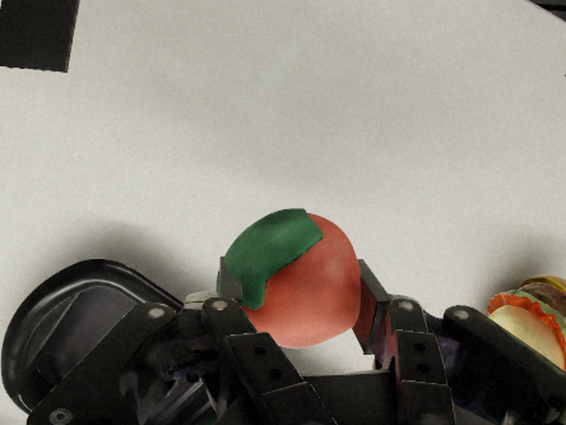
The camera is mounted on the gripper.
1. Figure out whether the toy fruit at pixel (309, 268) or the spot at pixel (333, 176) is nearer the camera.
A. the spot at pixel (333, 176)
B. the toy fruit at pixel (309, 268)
B.
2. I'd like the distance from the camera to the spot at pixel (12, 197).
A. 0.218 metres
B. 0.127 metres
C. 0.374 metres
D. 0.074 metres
A.
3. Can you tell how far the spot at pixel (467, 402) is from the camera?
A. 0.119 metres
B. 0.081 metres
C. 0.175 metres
A.
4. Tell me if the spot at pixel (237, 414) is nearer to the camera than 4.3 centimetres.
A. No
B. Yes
A.
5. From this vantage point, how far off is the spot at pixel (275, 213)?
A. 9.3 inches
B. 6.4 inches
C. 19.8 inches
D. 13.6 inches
B.
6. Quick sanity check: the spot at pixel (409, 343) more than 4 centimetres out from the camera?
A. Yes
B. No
A.
